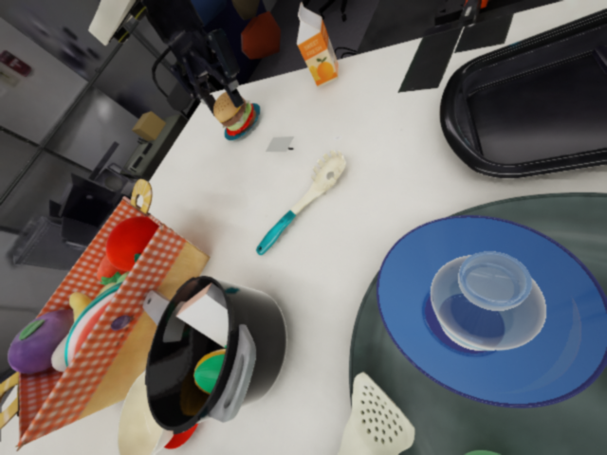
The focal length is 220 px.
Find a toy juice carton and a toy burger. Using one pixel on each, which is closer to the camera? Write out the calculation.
Toy juice carton: pixel (319, 62), depth ≈ 35.8 cm
Toy burger: pixel (225, 112), depth ≈ 41.0 cm
Compare the depths: 35.8 < 41.0
Closer to the camera: toy juice carton
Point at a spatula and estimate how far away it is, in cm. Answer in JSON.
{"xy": [363, 441], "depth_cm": 14.1}
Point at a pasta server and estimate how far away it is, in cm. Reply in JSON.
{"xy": [321, 186], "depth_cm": 29.4}
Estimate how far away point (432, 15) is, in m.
0.387
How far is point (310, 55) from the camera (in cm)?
35.0
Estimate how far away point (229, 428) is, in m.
0.225
